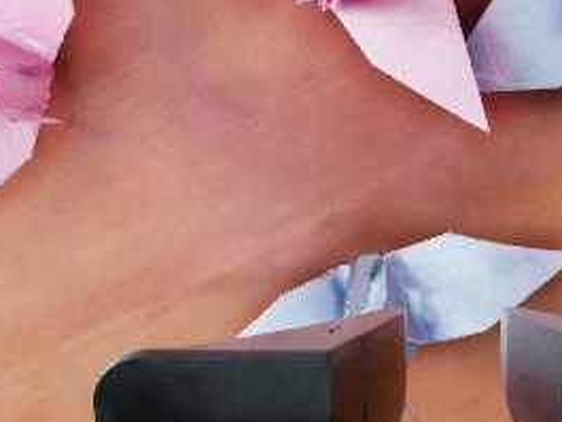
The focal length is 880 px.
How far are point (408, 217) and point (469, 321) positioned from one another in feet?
0.13

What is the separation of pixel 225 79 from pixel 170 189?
4.4cm

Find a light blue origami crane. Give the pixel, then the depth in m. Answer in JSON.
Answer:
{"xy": [529, 37], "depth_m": 0.256}

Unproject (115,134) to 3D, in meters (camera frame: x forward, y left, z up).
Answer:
(0.305, 0.054, 0.026)

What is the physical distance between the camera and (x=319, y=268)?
0.31m

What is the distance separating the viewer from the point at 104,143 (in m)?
0.31

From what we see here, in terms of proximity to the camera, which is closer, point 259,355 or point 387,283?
point 259,355

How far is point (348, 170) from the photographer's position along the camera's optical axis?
29.5 cm

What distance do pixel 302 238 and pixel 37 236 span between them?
92 mm

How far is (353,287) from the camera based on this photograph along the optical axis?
10.30 inches

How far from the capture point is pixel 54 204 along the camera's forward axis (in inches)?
12.51

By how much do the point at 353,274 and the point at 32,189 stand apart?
0.386 ft

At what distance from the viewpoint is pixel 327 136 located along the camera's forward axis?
292 mm

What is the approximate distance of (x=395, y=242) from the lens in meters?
0.30

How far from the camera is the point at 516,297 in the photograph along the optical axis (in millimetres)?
278

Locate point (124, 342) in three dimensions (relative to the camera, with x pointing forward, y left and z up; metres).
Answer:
(0.332, 0.055, -0.047)
